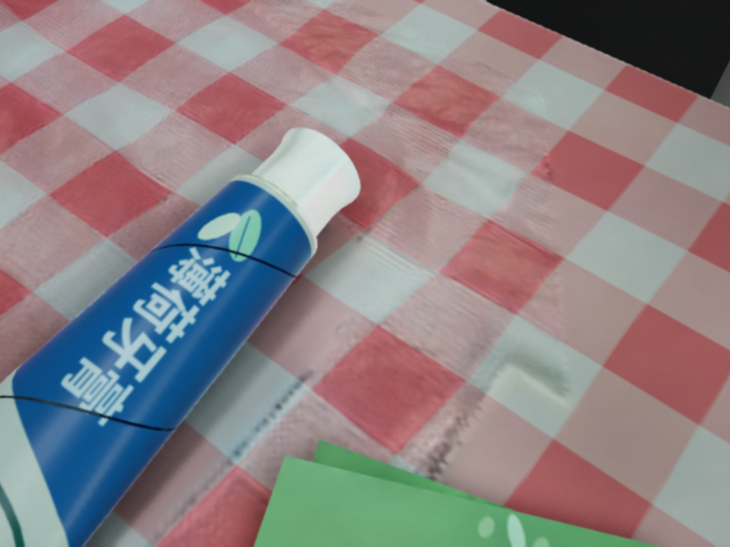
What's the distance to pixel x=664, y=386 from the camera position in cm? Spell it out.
Twenty-four centimetres.
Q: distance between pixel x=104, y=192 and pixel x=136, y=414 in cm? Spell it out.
Eleven centimetres.
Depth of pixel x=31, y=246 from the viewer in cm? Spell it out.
Twenty-six centimetres.
